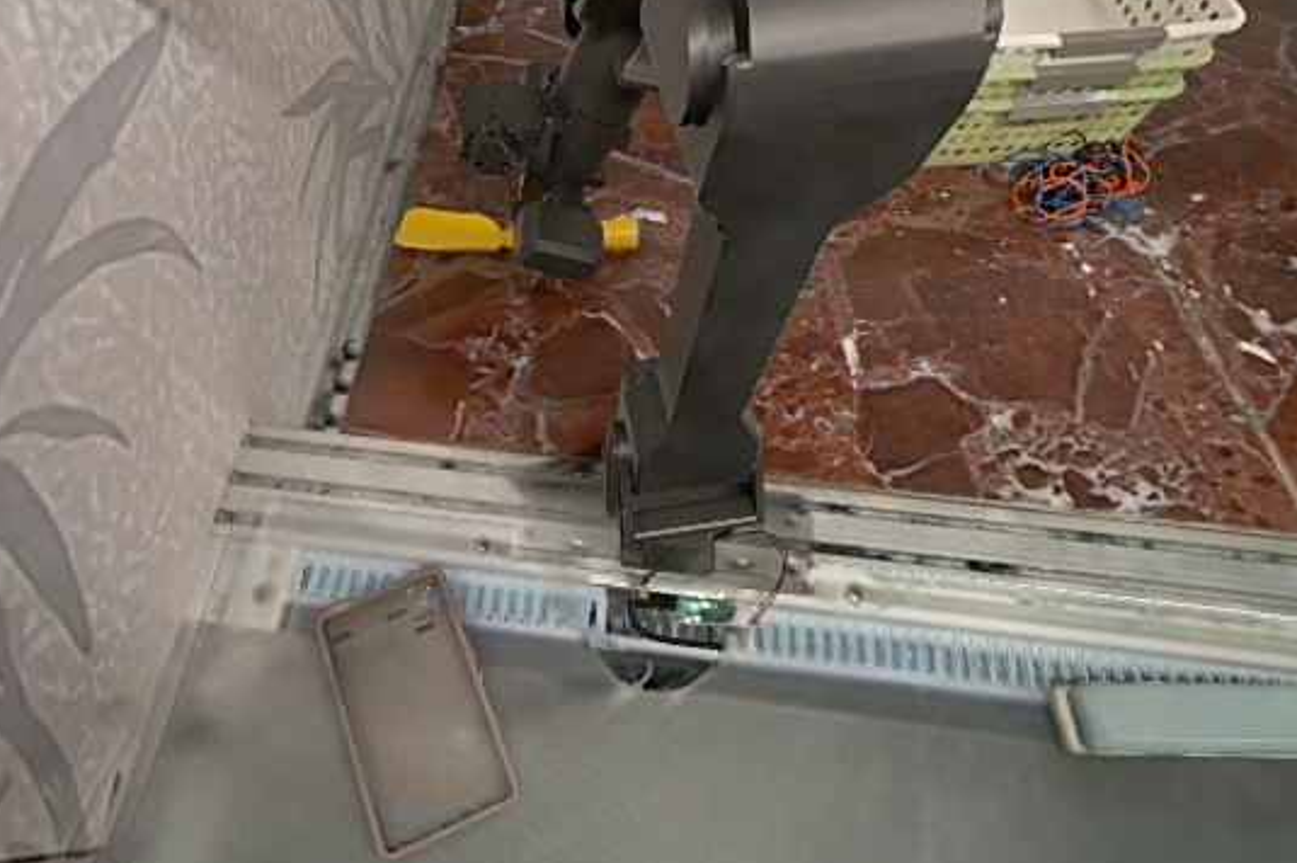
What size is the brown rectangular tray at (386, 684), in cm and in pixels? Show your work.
True size ~ 15.1 cm
Edges: (368, 592), (454, 831)
Size in the image = sqrt((454 - 368)**2 + (831 - 592)**2) = 254 px
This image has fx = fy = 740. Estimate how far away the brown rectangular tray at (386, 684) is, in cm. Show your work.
Distance = focal length * true size / size in the image = 740 * 15.1 / 254 = 44.0 cm
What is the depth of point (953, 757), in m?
0.45
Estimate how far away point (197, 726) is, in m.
0.47
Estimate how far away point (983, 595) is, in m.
0.50
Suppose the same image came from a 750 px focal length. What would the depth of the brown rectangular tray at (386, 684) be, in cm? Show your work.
Distance = focal length * true size / size in the image = 750 * 15.1 / 254 = 44.6 cm
